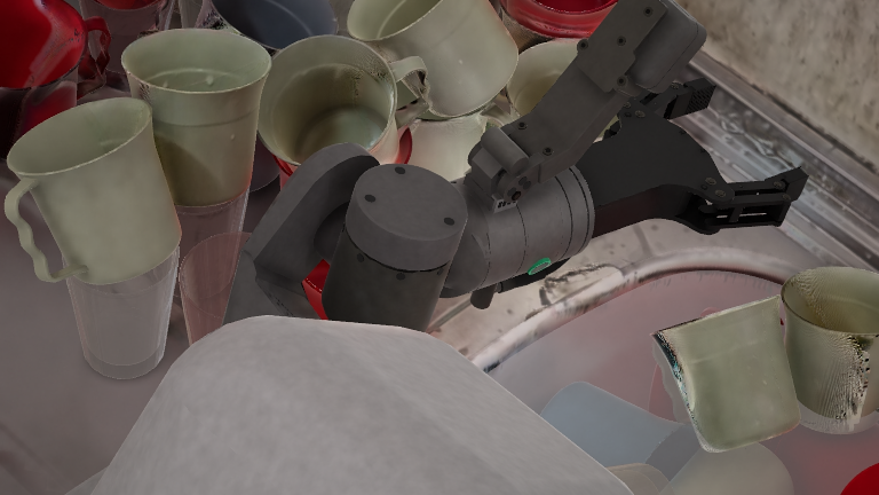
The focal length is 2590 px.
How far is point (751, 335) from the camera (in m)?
1.581
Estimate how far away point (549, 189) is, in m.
1.323
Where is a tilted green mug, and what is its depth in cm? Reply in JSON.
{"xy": [746, 386], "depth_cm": 157.9}
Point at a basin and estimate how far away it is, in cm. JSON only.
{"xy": [490, 355], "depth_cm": 161.6}
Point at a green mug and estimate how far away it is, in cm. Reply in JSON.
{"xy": [116, 189], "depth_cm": 146.5}
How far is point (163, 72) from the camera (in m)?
1.560
